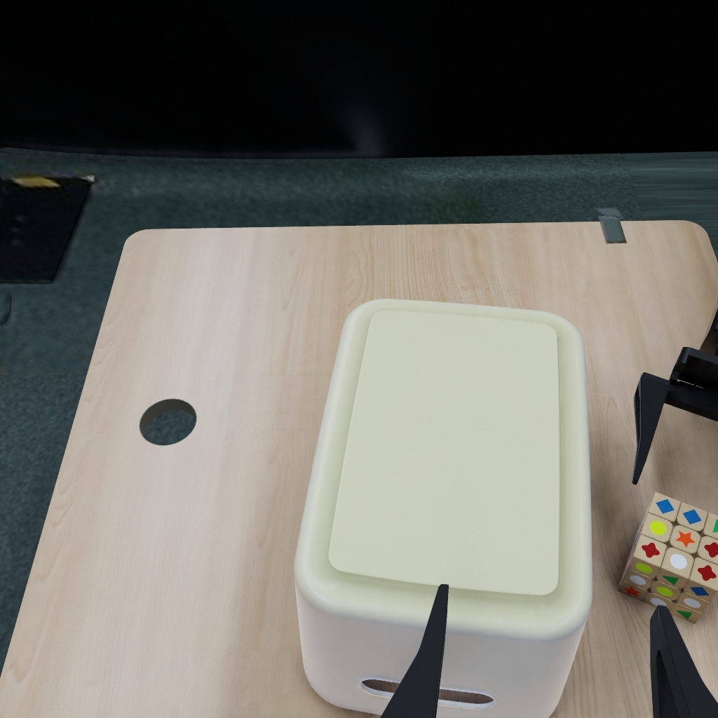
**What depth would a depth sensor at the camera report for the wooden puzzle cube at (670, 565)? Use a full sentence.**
The distance from the camera to the wooden puzzle cube at (670, 565) comes out to 57.0 centimeters.

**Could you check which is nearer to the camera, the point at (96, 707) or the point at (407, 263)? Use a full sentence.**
The nearer to the camera, of the point at (96, 707) and the point at (407, 263), is the point at (96, 707).

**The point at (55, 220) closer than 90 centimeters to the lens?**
no

